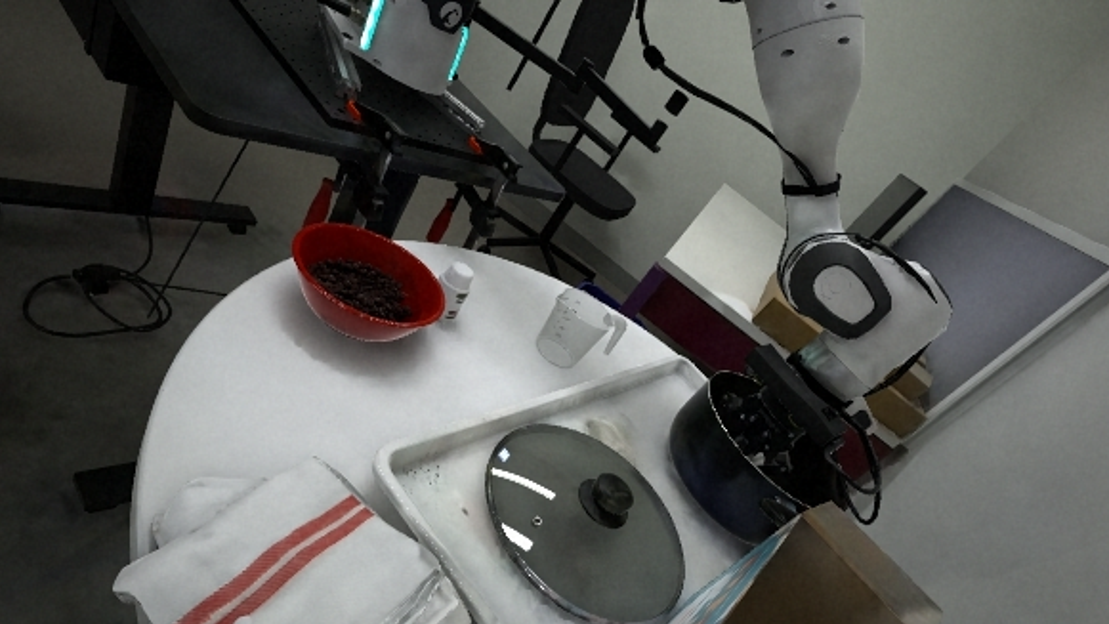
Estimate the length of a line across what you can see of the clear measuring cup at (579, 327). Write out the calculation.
Actual span: about 11.2 cm
Edges: (553, 365), (599, 301)
Span in the image = sqrt((599 - 553)^2 + (365 - 301)^2) = 79 px
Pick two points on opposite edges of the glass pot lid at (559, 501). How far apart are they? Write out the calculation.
Actual span: about 24.0 cm
Edges: (500, 442), (669, 612)
Span in the image = sqrt((669 - 500)^2 + (612 - 442)^2) = 240 px
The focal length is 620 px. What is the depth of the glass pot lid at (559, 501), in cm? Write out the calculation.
Distance from the camera = focal length * actual span / span in the image = 620 * 24.0 / 240 = 62.0 cm
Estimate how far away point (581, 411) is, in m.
0.793
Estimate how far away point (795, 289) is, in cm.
69.2
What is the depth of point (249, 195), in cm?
199.5
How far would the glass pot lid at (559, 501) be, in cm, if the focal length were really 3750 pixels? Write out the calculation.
Distance from the camera = focal length * actual span / span in the image = 3750 * 24.0 / 240 = 375.0 cm
